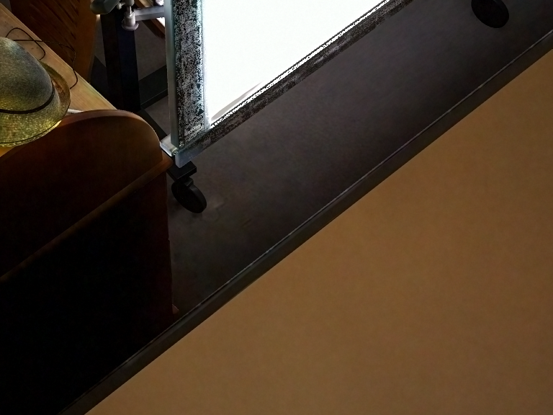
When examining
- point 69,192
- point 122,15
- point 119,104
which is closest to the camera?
point 69,192

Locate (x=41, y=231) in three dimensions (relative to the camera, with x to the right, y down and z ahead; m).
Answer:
(-0.517, 0.053, 4.185)

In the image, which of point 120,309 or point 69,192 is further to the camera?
point 120,309

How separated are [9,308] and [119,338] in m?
0.546

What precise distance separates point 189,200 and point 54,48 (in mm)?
581

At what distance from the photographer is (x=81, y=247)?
4.338m

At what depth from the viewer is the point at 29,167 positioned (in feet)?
13.047

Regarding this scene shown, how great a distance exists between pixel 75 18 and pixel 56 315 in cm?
75.0

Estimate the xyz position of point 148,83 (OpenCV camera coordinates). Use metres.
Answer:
(-0.349, -0.340, 5.201)

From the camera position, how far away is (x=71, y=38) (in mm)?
4733

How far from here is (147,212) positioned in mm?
4457

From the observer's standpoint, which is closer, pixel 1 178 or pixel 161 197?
pixel 1 178

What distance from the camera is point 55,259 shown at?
4.288 meters

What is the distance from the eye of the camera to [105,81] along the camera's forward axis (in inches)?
204.81

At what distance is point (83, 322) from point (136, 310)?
0.199 meters

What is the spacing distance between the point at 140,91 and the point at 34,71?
1.338m

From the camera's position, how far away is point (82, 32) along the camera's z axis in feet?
15.297

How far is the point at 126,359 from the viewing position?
16.033 ft

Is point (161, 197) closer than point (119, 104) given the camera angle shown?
Yes

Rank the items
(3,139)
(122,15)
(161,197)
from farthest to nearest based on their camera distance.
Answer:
(122,15) → (161,197) → (3,139)

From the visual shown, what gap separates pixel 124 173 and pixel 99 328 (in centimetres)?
54.1

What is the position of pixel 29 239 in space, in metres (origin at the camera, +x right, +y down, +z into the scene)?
(-0.542, 0.070, 4.169)

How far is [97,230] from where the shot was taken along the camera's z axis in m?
4.341
